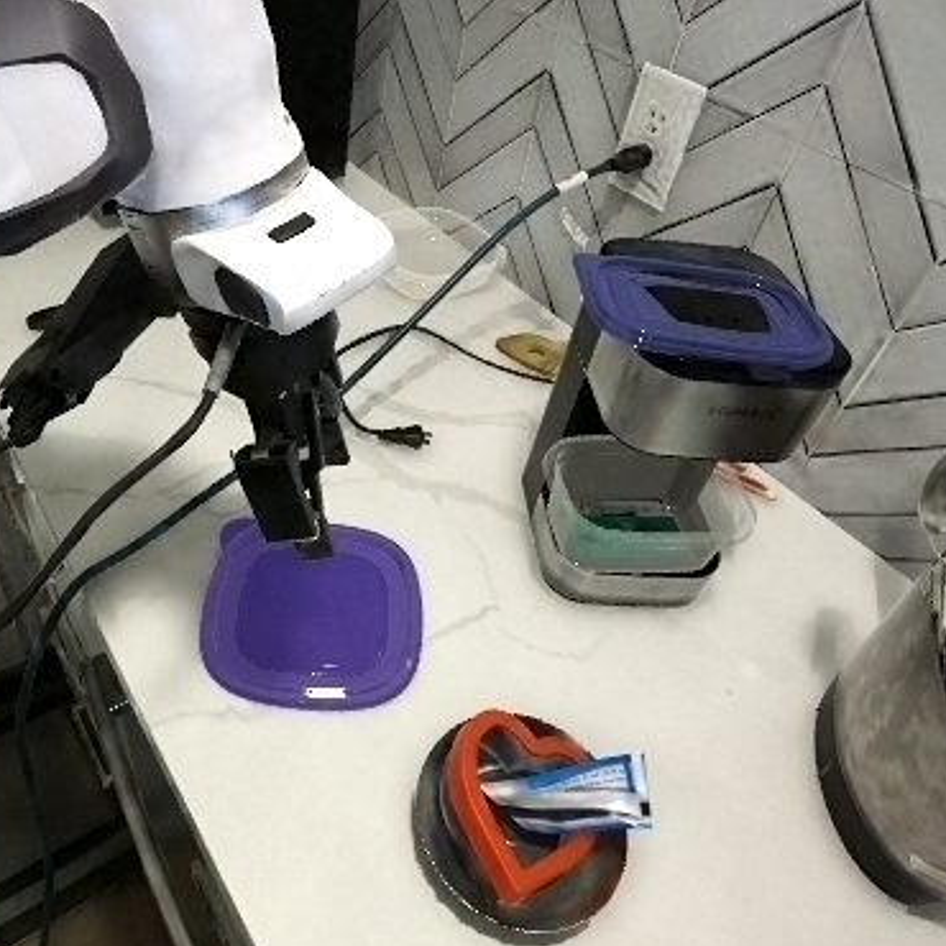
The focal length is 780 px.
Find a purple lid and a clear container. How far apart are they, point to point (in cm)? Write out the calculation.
Purple lid: at (290, 620), depth: about 61.0 cm
Clear container: at (717, 510), depth: about 62.9 cm
Difference in the image plane: about 35.1 cm
Depth difference = 62.9 - 61.0 = 1.9 cm
Straight-line distance = sqrt(difference in the image plane^2 + depth difference^2) = sqrt(35.1^2 + 1.9^2) = 35.2 cm
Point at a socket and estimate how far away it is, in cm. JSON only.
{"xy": [681, 106], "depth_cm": 74.6}
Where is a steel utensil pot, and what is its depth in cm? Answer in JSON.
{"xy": [885, 691], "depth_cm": 50.0}
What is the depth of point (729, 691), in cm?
60.9
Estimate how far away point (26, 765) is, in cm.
72.2
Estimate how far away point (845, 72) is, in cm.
62.8
